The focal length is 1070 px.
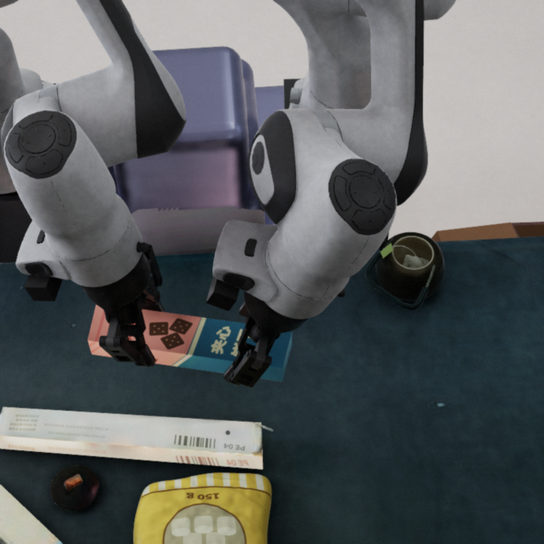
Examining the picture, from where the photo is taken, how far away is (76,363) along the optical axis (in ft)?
4.59

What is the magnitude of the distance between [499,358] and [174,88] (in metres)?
0.59

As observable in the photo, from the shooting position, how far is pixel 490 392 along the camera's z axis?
4.493ft

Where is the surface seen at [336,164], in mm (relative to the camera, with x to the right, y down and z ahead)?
(59, -97, 971)

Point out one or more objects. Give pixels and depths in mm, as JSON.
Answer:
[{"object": "tea bag", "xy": [411, 263], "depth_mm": 1434}, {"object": "black round lid", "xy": [80, 481], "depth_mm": 1282}, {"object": "dark round pot", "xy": [395, 287], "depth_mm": 1427}, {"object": "long white carton", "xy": [176, 436], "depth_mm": 1295}]

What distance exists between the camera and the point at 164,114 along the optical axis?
1.06 metres

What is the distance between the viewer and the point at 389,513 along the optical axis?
1.28 m

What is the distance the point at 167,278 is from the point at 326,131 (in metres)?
0.51

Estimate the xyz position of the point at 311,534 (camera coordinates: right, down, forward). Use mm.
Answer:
(46, 309, 1264)

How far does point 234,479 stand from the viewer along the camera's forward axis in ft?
4.18

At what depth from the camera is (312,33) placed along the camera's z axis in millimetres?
1342

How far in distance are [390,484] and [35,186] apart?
23.01 inches

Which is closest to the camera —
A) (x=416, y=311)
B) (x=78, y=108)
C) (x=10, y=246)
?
(x=78, y=108)

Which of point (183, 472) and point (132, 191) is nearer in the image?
point (183, 472)

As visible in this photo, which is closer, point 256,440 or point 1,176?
point 256,440

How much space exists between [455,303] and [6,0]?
2.288ft

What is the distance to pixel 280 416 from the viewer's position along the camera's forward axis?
135.2 centimetres

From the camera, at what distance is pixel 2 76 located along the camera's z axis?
55.17 inches
